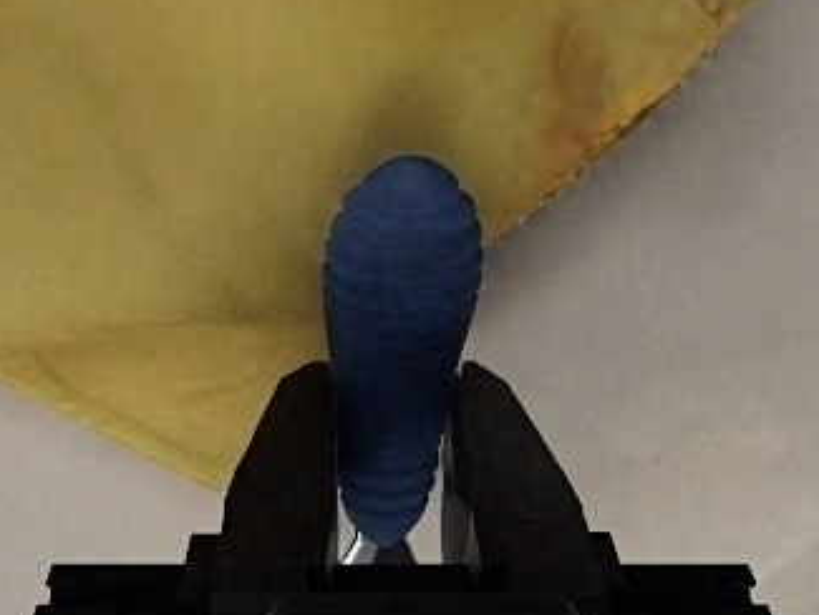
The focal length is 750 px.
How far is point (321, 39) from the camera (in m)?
0.11
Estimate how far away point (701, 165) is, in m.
0.14
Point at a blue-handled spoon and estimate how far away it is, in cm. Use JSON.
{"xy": [391, 245], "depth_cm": 9.6}
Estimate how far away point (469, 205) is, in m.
0.10
